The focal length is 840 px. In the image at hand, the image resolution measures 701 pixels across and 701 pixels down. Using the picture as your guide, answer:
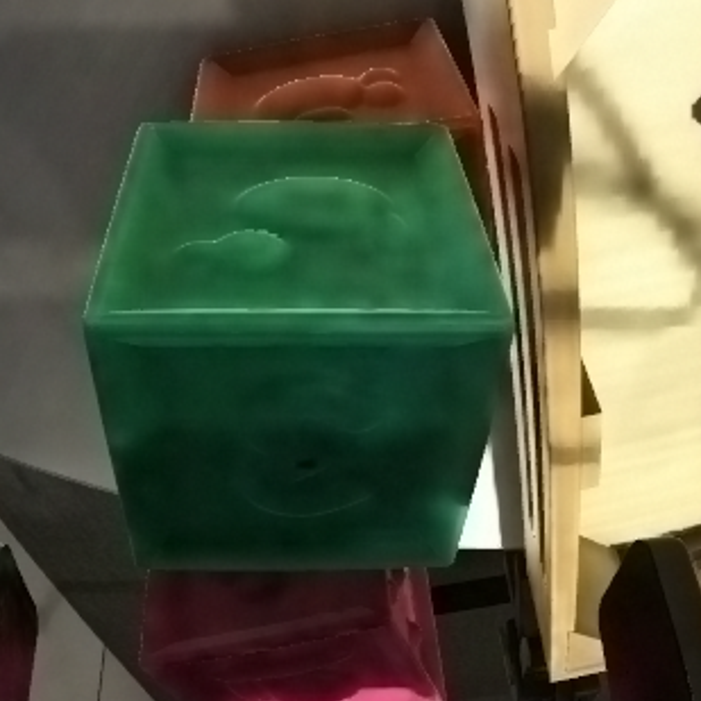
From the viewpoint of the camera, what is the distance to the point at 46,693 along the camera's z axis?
57.91 inches

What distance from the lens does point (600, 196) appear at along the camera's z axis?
0.690 feet

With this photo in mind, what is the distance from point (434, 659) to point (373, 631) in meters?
0.044

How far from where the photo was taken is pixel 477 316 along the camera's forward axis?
0.102m

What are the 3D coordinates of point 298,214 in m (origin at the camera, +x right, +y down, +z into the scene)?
(-0.007, -0.020, 0.119)

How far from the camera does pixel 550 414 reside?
193mm

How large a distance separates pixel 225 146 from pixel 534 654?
13.85 inches

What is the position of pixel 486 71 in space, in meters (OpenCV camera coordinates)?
(0.030, -0.059, 0.170)

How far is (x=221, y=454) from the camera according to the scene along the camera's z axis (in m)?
0.120

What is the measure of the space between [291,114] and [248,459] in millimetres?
73

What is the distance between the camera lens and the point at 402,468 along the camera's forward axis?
0.408 ft

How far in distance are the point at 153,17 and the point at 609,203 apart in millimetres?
124

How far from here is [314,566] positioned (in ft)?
0.441

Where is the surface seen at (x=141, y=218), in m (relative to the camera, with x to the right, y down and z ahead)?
(-0.030, -0.019, 0.117)

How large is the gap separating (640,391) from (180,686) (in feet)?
0.562

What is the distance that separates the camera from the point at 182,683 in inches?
6.61

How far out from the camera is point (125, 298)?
104 mm
